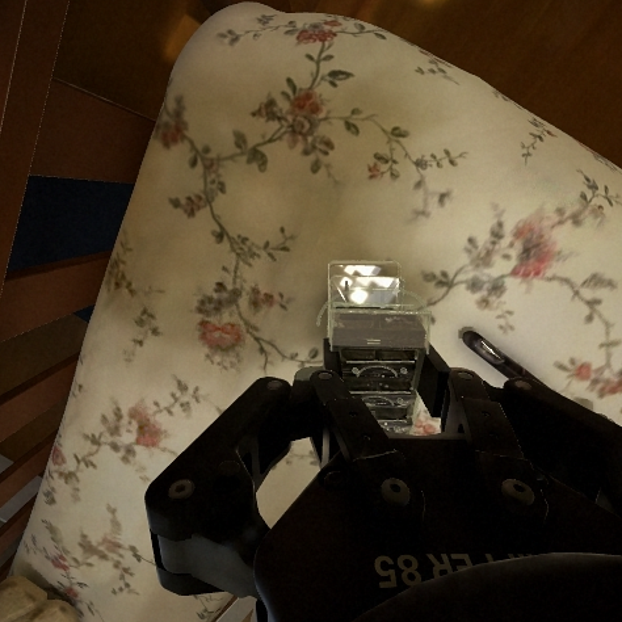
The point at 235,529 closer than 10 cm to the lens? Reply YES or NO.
YES.
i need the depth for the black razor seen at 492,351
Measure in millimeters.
226 mm.
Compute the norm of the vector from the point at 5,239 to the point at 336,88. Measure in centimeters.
20.9 cm.
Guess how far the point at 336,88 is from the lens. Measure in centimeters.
21.3 cm.
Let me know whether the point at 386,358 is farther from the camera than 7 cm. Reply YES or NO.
YES.
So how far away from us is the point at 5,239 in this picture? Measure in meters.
0.188 m.
